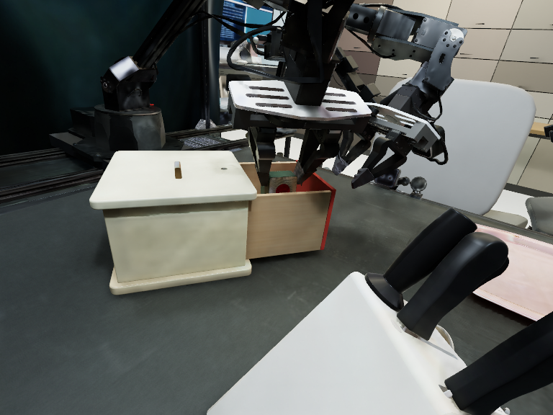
Going straight from the white box at 220,212 to the kitchen knife at 491,248 covers 230 mm.
Going straight from the spot at 533,284 to the spot at 360,176 covers 261 mm.
Going straight from the spot at 500,312 to the spot at 417,187 covers 332 mm.
Going straight from the spot at 265,381 to the spot at 33,349 covers 211 mm.
Looking through the camera, the white box at 220,212 is about 293 mm away.
In this image, the depth of the kitchen knife at 491,248 is roughly 113 mm.
